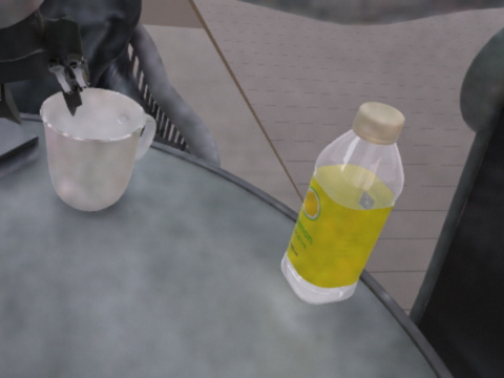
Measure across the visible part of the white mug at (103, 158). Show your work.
True size ≈ 11.6 cm
Endpoints: (93, 88), (111, 204)
Apparent size = sqrt((111 - 93)^2 + (204 - 88)^2) = 117 px
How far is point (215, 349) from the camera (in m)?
0.429
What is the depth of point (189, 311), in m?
0.456
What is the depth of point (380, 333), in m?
0.465
